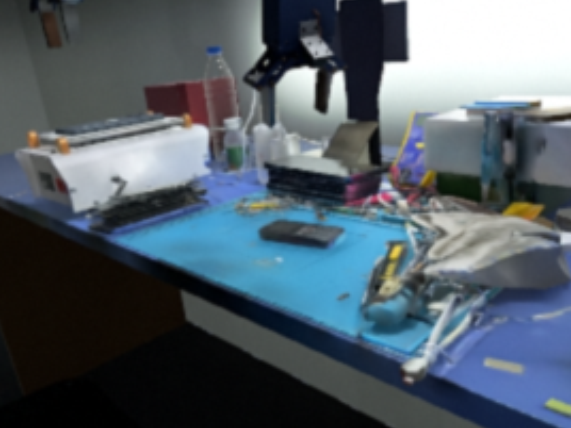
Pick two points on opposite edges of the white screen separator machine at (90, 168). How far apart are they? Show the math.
True span ≈ 30.7 cm
Edges: (25, 176), (210, 154)
Apparent span = √((210 − 25)² + (176 − 154)²) = 186 px
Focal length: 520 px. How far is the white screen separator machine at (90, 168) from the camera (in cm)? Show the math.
Distance from the camera = focal length × true span ÷ apparent span = 520 × 30.7 ÷ 186 = 85.8 cm
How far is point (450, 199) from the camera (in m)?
0.61
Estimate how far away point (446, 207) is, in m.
0.59
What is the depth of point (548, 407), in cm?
30.4
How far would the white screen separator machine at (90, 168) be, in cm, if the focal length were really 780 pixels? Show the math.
Distance from the camera = focal length × true span ÷ apparent span = 780 × 30.7 ÷ 186 = 128.7 cm
